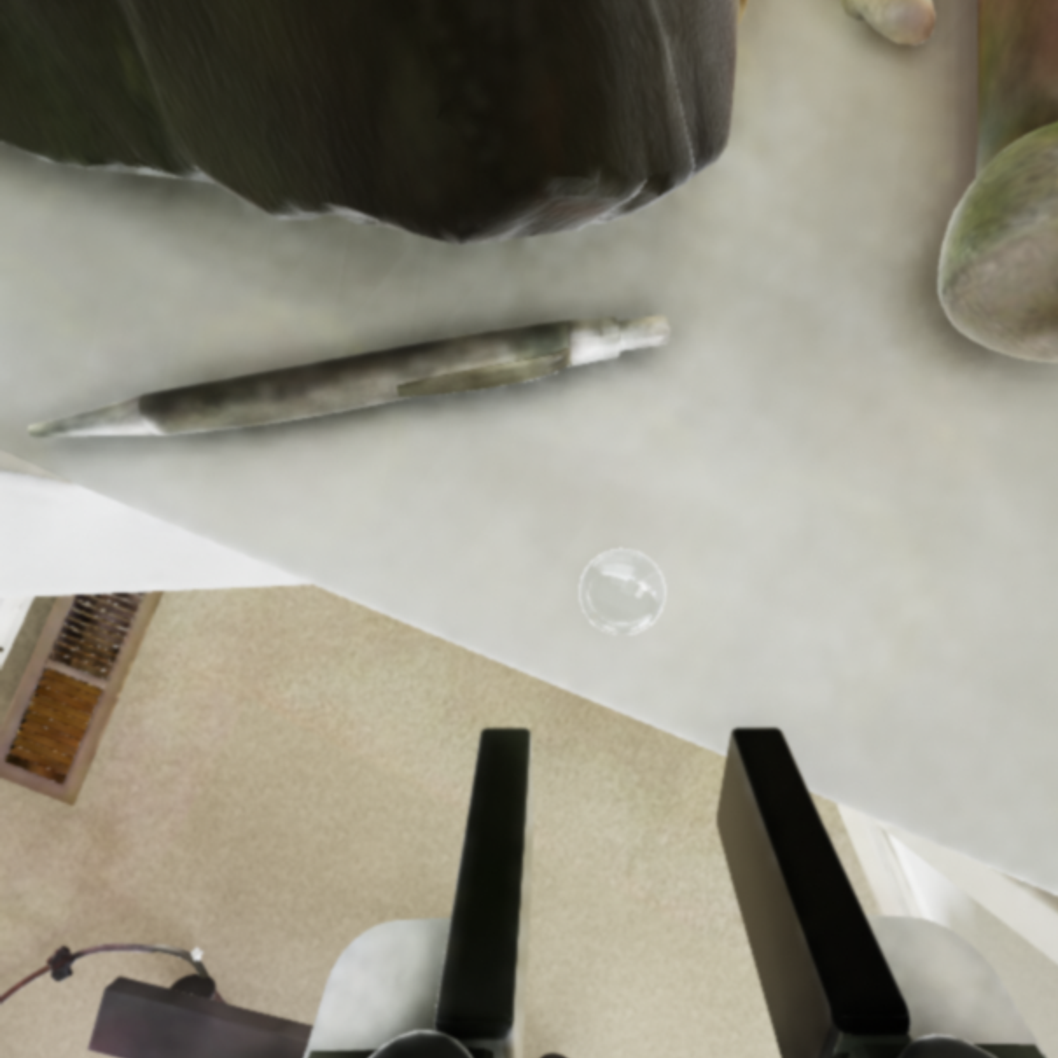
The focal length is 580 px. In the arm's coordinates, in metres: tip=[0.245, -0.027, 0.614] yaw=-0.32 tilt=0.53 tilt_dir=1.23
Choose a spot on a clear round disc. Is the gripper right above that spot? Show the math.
Clear round disc: at (618, 598)
Where the gripper would land: (563, 600)
Error right in the image ≈ 0.002 m
Error up in the image ≈ 0.026 m
Image right, in the arm's axes = (cos(yaw), sin(yaw)) = (cos(-0.32), sin(-0.32)) = (0.949, -0.315)
Image up, in the arm's axes = (-sin(yaw), cos(yaw)) = (0.315, 0.949)
Move = error right × image right + error up × image up = 0.002 × (0.949, -0.315) + 0.026 × (0.315, 0.949) = (0.010, 0.024) m
Goal = tip + move = (0.245, -0.027) + (0.010, 0.024) = (0.255, -0.003) m
Distance to move = √(0.010² + 0.024²) = 0.026 m
Lined up (within 0.02 m)? 0.026 ≥ 0.02, so no
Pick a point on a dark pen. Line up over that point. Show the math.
Dark pen: at (177, 408)
Where the gripper would land: (563, 600)
Error right in the image ≈ -0.090 m
Error up in the image ≈ 0.066 m
Image right, in the arm's axes = (cos(yaw), sin(yaw)) = (cos(-0.32), sin(-0.32)) = (0.949, -0.315)
Image up, in the arm's axes = (-sin(yaw), cos(yaw)) = (0.315, 0.949)
Move = error right × image right + error up × image up = -0.090 × (0.949, -0.315) + 0.066 × (0.315, 0.949) = (-0.065, 0.091) m
Goal = tip + move = (0.245, -0.027) + (-0.065, 0.091) = (0.180, 0.064) m
Distance to move = √((-0.065)² + 0.091²) = 0.112 m
Lined up to begin with (within 0.02 m)? 0.112 ≥ 0.02, so no
